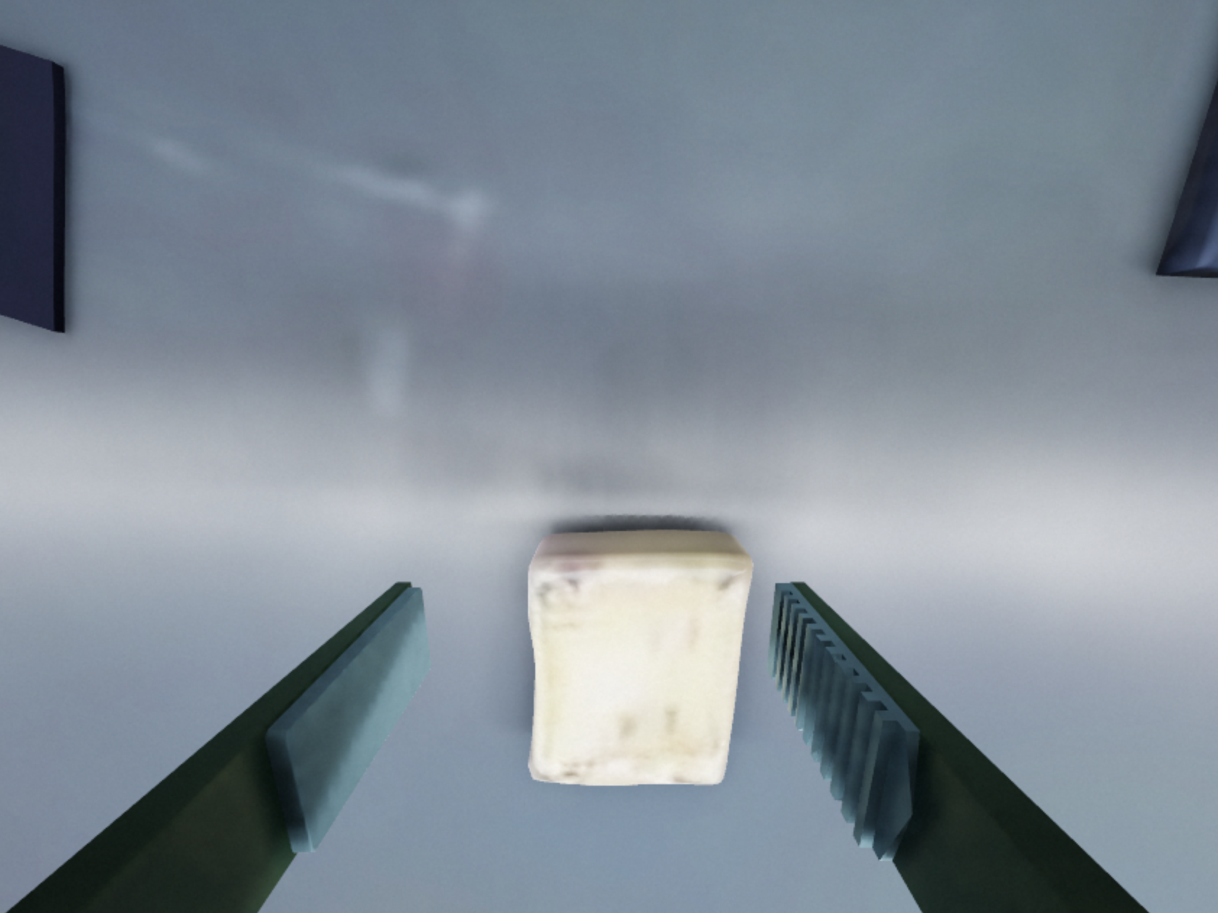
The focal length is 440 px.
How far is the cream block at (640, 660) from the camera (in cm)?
16.9
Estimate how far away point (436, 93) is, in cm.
13.3
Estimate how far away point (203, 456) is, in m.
0.161
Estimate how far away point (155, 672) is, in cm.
18.4
